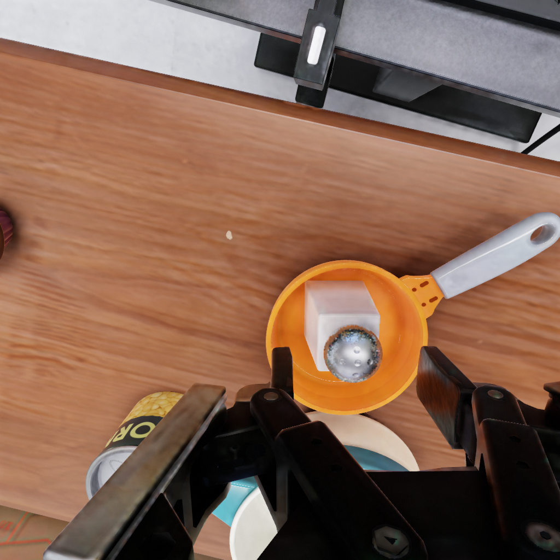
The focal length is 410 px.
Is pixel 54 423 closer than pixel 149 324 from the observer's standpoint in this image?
No

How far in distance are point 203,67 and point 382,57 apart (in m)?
0.773

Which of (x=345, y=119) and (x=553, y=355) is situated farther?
(x=553, y=355)

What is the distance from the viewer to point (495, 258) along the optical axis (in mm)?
202

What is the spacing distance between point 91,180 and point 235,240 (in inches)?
3.62

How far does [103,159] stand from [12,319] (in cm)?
13.1

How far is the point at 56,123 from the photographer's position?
232mm

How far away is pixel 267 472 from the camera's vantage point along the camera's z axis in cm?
11.8

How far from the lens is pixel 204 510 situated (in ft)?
0.349

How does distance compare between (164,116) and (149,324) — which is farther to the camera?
(149,324)

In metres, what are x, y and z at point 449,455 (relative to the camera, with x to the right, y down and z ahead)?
(0.116, 0.120, 0.279)

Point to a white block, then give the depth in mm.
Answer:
[354,351], 169 mm

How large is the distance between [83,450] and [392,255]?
267 mm

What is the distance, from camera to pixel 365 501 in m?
0.075

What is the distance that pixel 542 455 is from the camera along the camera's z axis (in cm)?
8.6

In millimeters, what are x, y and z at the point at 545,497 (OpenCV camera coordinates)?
(49, 40, 75)

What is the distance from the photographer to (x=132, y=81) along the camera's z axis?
8.73 inches

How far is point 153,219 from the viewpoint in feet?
0.804
